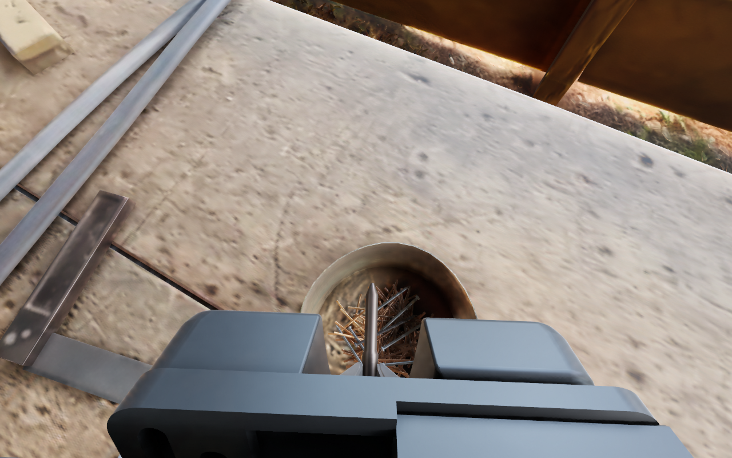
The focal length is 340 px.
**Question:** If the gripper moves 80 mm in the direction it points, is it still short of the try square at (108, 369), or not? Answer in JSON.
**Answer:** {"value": false}

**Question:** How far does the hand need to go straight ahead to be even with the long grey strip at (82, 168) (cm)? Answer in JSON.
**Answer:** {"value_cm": 17.3}

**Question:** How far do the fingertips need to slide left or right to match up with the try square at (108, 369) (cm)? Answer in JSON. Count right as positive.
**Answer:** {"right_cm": -18.7}

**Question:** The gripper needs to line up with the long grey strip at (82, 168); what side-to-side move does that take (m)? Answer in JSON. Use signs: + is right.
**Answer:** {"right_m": -0.258}

